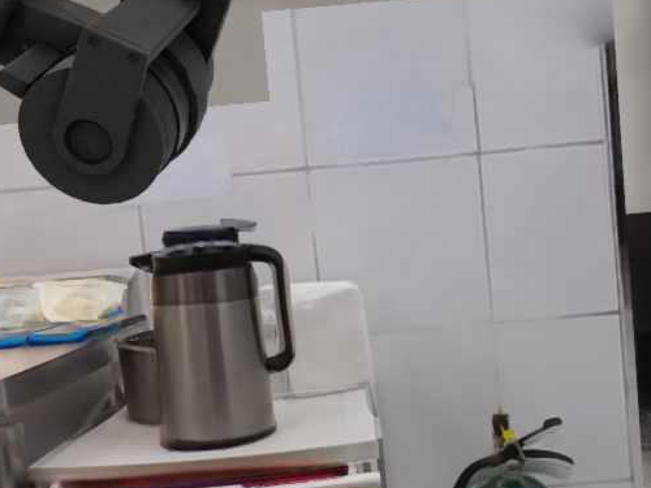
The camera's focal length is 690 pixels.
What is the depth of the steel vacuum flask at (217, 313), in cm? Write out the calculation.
True span ≈ 25.7 cm
Edges: (200, 225), (243, 443)
Apparent span = √((243 − 200)² + (443 − 225)²) = 222 px
Distance from the camera = focal length × true span ÷ apparent span = 690 × 25.7 ÷ 222 = 79.9 cm
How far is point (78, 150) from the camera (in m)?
0.353
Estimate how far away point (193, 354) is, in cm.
79.3
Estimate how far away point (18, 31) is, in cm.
37.7
